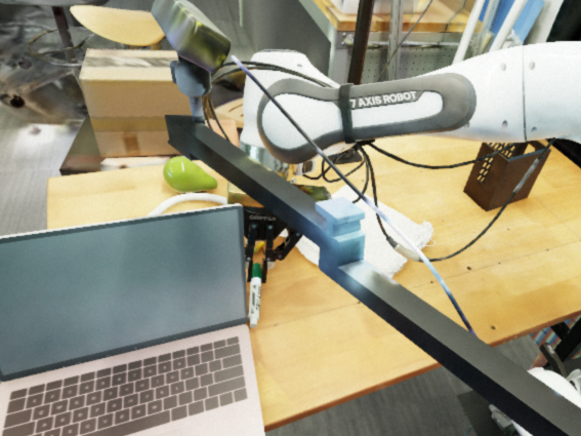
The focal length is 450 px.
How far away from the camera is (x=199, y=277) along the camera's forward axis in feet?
2.045

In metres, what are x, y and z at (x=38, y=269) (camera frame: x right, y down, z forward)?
(-0.274, 0.058, 0.553)

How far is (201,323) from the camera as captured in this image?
0.666 meters

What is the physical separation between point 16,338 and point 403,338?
1.679 feet

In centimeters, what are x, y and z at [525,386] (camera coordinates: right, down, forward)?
(16.0, 11.5, 28.4)

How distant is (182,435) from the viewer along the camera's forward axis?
0.575 m

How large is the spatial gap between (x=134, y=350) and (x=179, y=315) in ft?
0.255

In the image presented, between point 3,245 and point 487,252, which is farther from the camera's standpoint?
point 487,252

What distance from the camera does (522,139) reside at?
0.498 m

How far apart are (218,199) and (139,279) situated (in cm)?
33.1

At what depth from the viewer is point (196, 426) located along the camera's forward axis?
583mm

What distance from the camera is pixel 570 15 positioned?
1.195 m

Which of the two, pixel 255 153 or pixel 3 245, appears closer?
pixel 3 245

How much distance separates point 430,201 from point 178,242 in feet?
1.905

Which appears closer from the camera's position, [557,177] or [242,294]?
[242,294]

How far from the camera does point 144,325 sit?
2.094ft

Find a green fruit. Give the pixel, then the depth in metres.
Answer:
(177, 173), 0.893 metres

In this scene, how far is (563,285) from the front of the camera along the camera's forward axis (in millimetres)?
790
